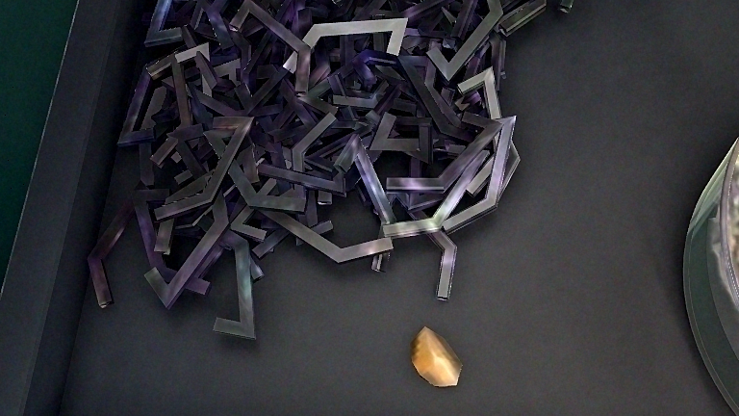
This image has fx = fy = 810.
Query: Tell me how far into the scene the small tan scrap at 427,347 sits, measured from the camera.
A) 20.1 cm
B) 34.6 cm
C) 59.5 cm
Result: A) 20.1 cm
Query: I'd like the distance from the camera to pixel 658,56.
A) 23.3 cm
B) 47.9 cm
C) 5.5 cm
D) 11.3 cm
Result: A) 23.3 cm
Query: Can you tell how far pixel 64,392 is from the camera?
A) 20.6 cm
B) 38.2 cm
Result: A) 20.6 cm
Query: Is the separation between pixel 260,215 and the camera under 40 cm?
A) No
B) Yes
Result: B) Yes
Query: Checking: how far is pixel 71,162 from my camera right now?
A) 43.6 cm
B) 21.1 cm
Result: B) 21.1 cm
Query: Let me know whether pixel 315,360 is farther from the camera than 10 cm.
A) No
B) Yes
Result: B) Yes
